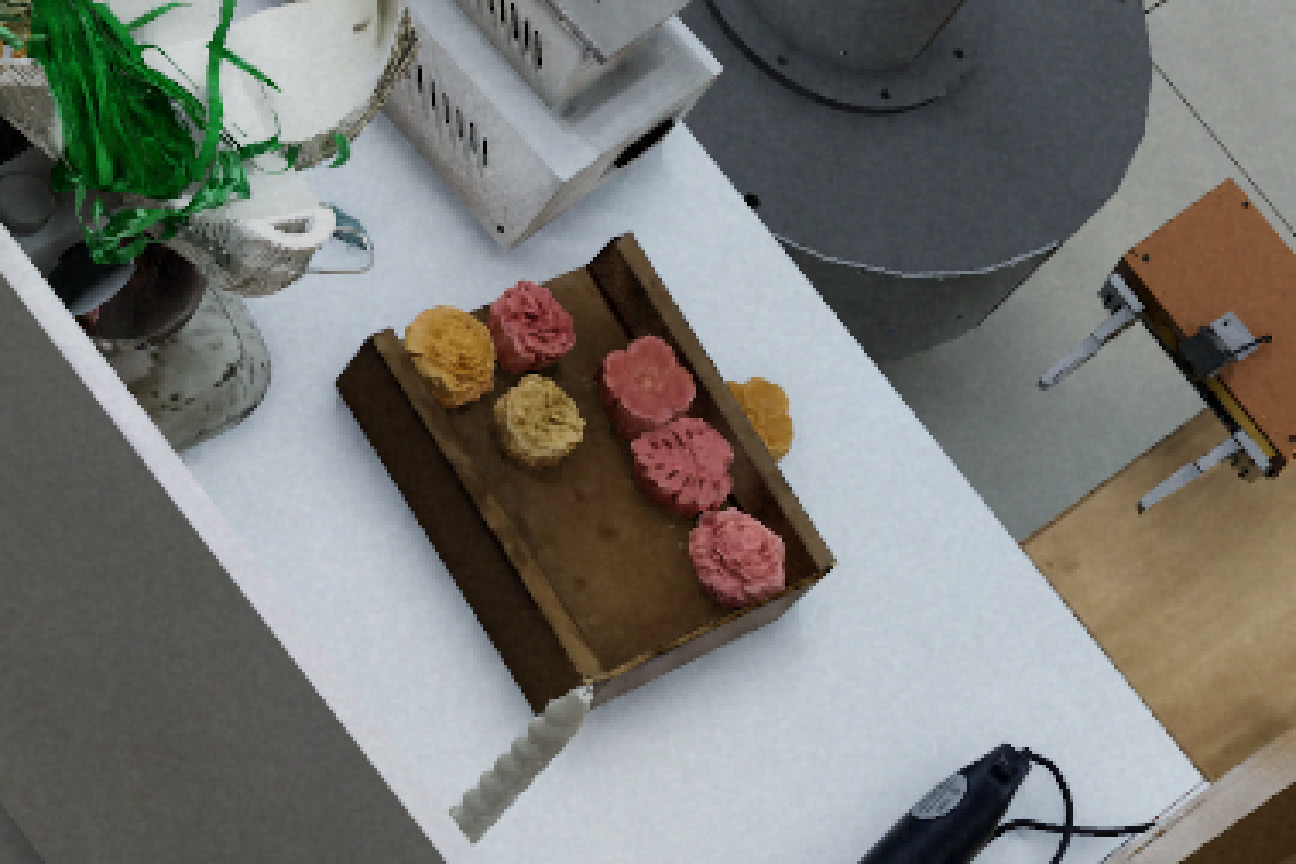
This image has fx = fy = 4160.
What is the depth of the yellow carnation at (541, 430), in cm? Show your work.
Real span ≈ 4.7 cm
Edge pixels: (507, 390), (563, 455)
Span in pixels = sqrt((563 - 507)^2 + (455 - 390)^2) = 86 px
Distance from the camera = focal length * real span / span in pixels = 4160 * 4.7 / 86 = 227.3 cm
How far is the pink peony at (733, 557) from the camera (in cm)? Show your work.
Real span ≈ 5.3 cm
Edge pixels: (690, 557), (785, 557)
Span in pixels = 785 - 690 = 95 px
Distance from the camera = focal length * real span / span in pixels = 4160 * 5.3 / 95 = 232.1 cm
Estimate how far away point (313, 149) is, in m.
2.037
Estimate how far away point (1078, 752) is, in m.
2.381
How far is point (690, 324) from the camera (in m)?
2.414
